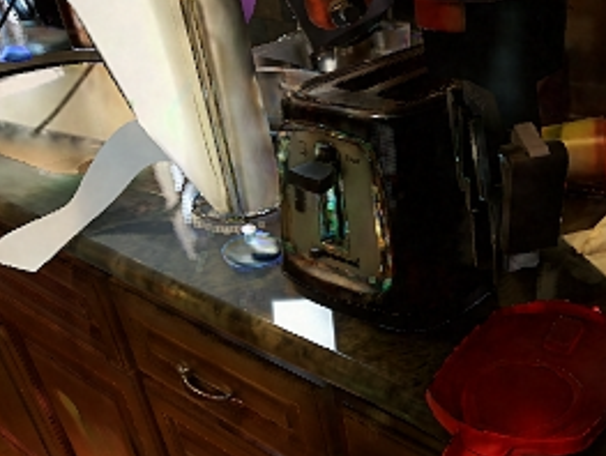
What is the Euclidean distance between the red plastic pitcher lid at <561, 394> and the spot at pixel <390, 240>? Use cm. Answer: about 18.1 centimetres
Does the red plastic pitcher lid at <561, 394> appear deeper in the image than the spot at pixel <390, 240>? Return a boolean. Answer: false
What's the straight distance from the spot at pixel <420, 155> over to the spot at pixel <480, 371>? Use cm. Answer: about 17.5 centimetres
